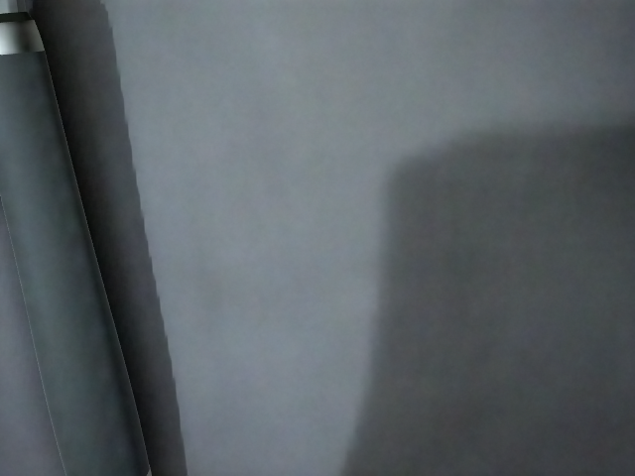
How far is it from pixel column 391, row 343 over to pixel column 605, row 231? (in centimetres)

4.3 cm.

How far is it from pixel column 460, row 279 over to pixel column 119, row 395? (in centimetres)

6.3 cm.

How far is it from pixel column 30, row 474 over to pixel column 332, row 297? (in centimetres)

7.0 cm.

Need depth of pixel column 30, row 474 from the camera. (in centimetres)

13.5 cm.

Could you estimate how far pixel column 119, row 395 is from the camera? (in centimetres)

11.9 cm.

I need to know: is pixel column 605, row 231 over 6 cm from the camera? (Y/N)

Y.

